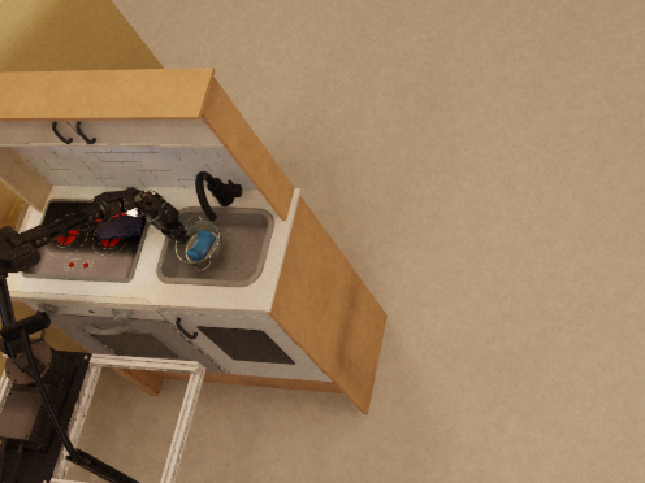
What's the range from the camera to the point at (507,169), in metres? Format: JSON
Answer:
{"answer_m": 2.91}
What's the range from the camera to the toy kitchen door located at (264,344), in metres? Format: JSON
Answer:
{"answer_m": 2.36}
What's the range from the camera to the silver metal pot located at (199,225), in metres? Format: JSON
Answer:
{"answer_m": 2.28}
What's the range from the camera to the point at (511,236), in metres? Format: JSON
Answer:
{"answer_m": 2.81}
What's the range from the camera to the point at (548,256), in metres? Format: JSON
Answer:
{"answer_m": 2.74}
